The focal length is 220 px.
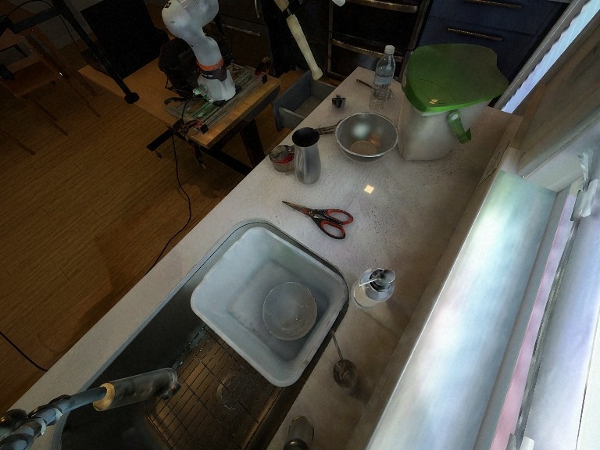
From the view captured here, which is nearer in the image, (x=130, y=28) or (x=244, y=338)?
(x=244, y=338)

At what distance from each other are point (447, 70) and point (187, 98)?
1.126m

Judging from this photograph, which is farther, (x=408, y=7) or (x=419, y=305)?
(x=408, y=7)

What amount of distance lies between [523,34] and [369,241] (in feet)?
6.087

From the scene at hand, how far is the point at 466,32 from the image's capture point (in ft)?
4.876

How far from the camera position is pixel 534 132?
21.55 inches

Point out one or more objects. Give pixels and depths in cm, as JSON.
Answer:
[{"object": "tall metal container", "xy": [302, 148], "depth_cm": 58.7}, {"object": "clear soap dispenser", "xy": [368, 284], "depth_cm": 43.9}, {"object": "round bowl", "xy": [283, 323], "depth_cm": 73.1}, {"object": "white bin", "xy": [432, 125], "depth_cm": 58.6}, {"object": "cream stick", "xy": [305, 51], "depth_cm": 83.4}, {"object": "steel mixing bowl", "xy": [370, 141], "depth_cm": 78.4}]

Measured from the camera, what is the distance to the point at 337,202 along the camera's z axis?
68.4 cm

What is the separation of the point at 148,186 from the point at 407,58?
94.30 inches

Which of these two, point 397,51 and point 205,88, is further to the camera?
point 397,51

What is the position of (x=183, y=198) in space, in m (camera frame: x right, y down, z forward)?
(-0.978, -0.221, 1.889)

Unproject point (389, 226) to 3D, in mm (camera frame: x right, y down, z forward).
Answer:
(253, 3, 635)

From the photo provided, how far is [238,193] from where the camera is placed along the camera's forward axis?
72.9 centimetres

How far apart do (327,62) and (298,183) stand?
6.956ft

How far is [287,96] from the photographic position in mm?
1035

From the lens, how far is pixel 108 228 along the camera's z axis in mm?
1811

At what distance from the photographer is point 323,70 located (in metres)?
2.316

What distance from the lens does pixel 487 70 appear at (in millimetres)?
548
